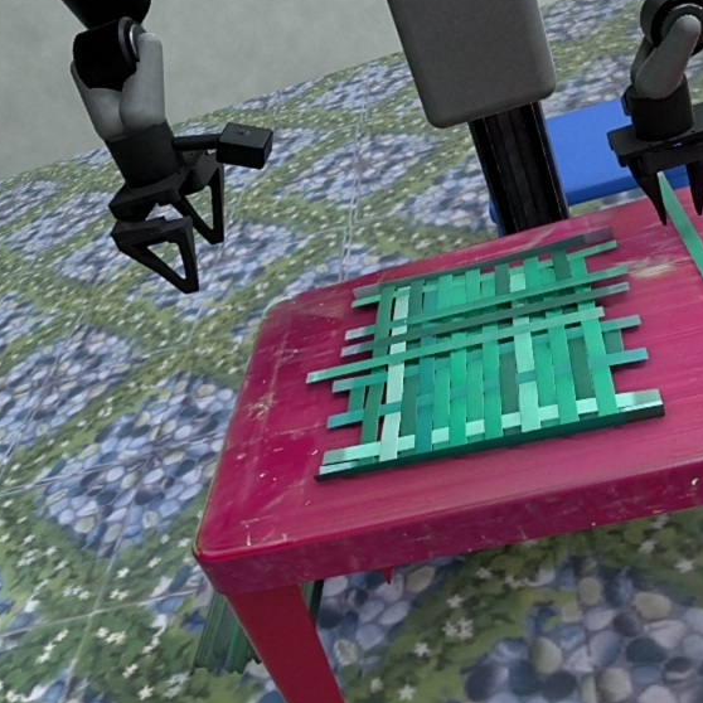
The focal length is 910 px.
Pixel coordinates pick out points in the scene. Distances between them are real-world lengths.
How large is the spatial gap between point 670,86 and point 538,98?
31.3cm

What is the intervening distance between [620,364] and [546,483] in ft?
0.47

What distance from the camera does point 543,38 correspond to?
3.499ft

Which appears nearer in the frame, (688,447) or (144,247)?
(688,447)

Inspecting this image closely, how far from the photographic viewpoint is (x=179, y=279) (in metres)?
0.81

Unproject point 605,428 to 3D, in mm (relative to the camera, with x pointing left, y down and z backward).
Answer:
(-206, 63, -731)

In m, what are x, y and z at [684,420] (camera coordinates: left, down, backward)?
(-0.262, 0.054, -0.706)

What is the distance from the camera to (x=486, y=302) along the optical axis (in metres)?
0.92

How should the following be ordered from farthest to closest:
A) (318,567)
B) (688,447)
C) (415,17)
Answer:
1. (415,17)
2. (318,567)
3. (688,447)

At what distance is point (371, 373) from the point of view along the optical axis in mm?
905

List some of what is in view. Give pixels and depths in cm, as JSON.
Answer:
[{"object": "green strip", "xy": [672, 202], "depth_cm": 97.2}, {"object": "green woven mat", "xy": [525, 426], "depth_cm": 75.4}]

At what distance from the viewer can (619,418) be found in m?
0.72

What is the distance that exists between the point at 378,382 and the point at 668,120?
1.206ft

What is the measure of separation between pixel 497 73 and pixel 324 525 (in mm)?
617

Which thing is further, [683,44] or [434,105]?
[434,105]

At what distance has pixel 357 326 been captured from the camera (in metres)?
1.00

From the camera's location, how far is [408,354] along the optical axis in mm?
897

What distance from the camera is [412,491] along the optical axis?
75.4cm
